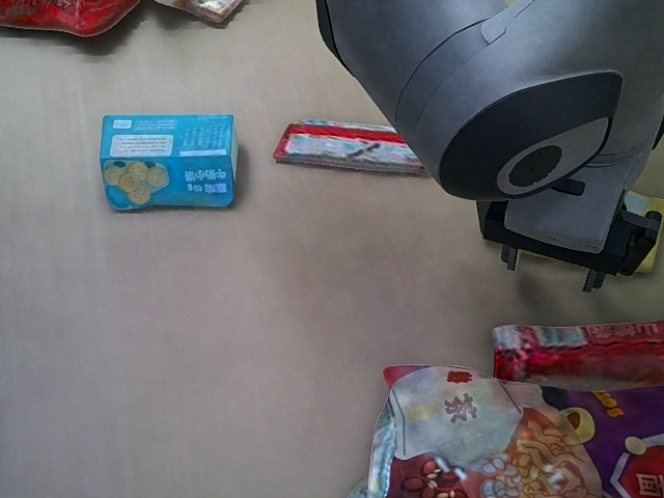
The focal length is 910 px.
between the blue box near (185, 142) and pixel (642, 488) which is further from camera -> the blue box near (185, 142)
Let me check the distance from the blue box near (185, 142) to pixel (350, 90). Use inches. -> 7.6 in
How much is the distance from pixel (468, 414) to pixel (73, 254) in inches? -> 14.8 in
Kindly provide the distance between pixel (642, 488) and pixel (355, 5). Use inches. -> 14.4 in
